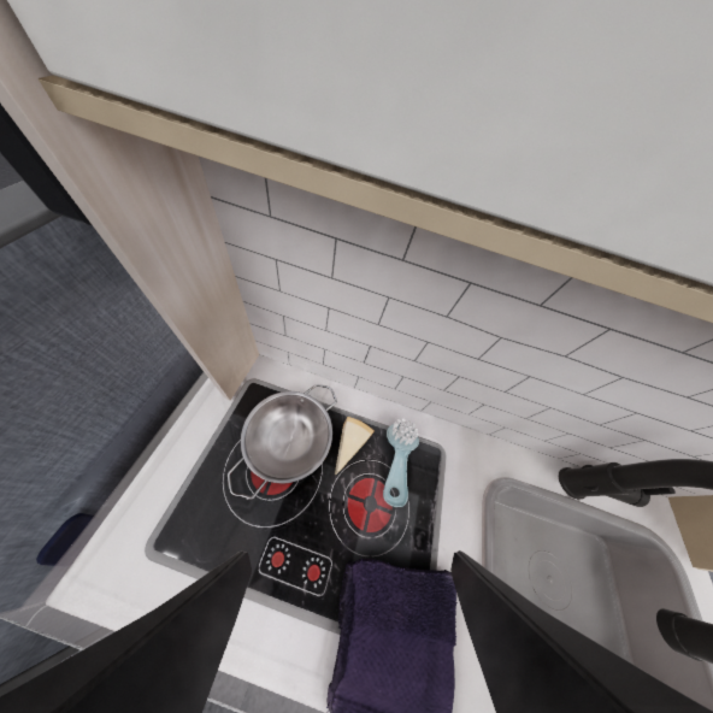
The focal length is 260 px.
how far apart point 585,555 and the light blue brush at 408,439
314 millimeters
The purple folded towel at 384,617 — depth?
238 millimeters
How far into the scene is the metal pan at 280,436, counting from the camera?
314 millimeters
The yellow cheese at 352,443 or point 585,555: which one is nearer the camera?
the yellow cheese at 352,443
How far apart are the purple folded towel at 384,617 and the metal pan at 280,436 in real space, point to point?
193 millimeters
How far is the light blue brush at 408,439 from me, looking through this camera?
307 millimeters
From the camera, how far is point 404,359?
274 millimeters
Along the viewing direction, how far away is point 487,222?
84 millimeters
